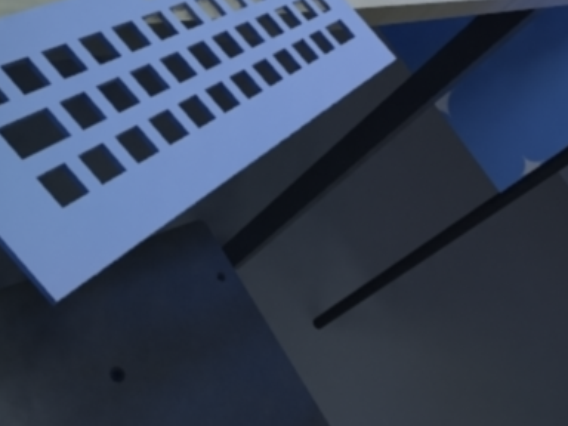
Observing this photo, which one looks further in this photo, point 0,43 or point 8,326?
point 8,326

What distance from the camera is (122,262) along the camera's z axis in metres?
0.63

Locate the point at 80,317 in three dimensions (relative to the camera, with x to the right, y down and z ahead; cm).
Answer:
(-15.8, 8.1, 57.8)

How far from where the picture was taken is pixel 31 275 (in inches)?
7.94

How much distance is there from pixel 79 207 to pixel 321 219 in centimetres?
126.9

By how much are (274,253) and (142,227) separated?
112.3 cm

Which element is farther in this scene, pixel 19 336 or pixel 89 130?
pixel 19 336

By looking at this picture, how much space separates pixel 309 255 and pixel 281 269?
8.7 centimetres

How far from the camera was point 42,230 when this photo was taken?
0.21 meters

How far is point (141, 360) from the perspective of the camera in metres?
0.59

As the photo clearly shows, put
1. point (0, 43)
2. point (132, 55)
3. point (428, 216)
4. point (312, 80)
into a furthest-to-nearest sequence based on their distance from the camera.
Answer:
point (428, 216) > point (312, 80) > point (132, 55) > point (0, 43)

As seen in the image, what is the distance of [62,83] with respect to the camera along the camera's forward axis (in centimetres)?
24.3

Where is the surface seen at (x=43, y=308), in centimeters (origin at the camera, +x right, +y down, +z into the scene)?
(-18.2, 7.2, 56.4)

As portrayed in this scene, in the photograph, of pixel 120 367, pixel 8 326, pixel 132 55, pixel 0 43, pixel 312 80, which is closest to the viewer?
pixel 0 43

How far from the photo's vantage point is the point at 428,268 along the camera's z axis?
1.61 meters

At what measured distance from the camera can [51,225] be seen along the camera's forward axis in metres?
0.21

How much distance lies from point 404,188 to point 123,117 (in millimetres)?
1507

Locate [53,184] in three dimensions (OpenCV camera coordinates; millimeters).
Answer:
(-355, -45, 1144)

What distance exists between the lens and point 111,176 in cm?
122.0

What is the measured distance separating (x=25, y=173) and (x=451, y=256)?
154.8 cm

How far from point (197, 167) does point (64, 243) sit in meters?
0.06

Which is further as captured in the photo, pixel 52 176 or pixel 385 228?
pixel 385 228

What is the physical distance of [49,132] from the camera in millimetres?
1191
